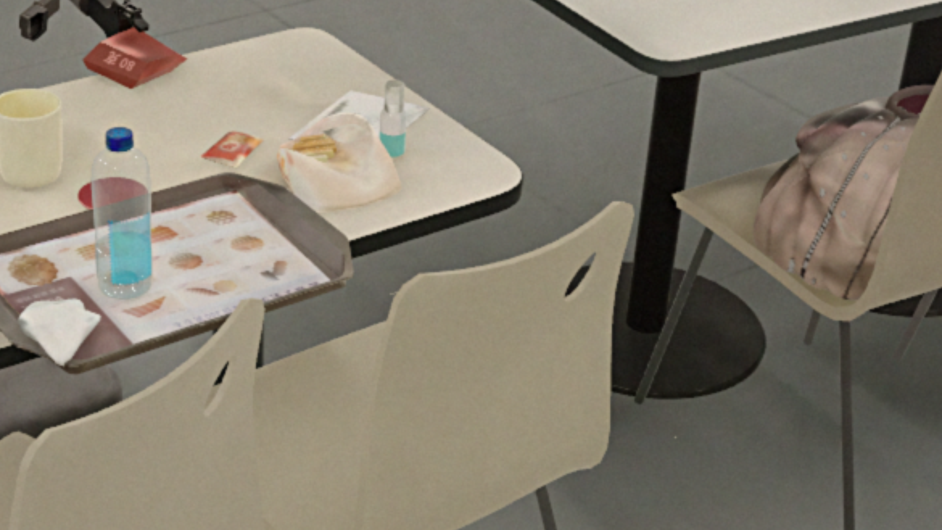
* **the cream cup at pixel (24, 158)/the chair at pixel (926, 263) closer to camera:** the cream cup
* **the clear water bottle at pixel (119, 268) breadth:** 0.06 m
* **the red box depth estimate:** 2.56 m
* **Euclidean distance the clear water bottle at pixel (119, 268) to the tray at pixel (277, 205):** 0.28 m
